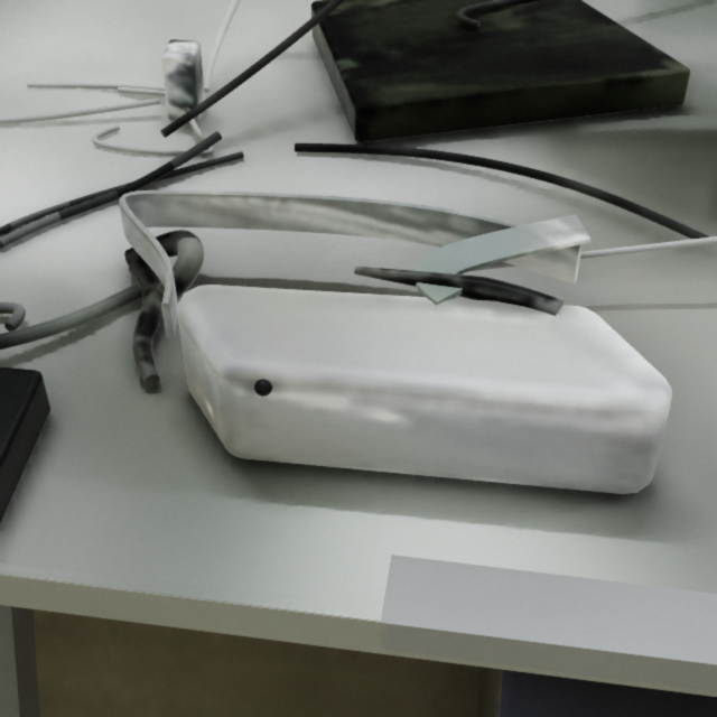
Query: whats closer to the camera the white rounded box seen at (443, 372) or the spot at pixel (661, 28)
a. the white rounded box seen at (443, 372) b. the spot at pixel (661, 28)
Result: a.
Query: The spot at pixel (508, 477) to the white rounded box seen at (443, 372), how far?
a. 3.8 inches b. 2.5 inches
Result: b.
Query: How far off is the spot at pixel (484, 184) from whoever took this picture?
a. 50.8 inches b. 29.2 inches
Result: b.
Query: Between the spot at pixel (689, 295) and the spot at pixel (280, 340), how far is it?
a. 9.4 inches b. 4.6 inches
Result: a.
Query: Estimate the distance that separates the spot at pixel (484, 184) and the spot at pixel (18, 238).
a. 10.5 inches b. 19.1 inches
Result: a.
Query: Is the spot at pixel (689, 295) set back farther from the camera than the spot at pixel (508, 477)?
a. No b. Yes
Result: b.
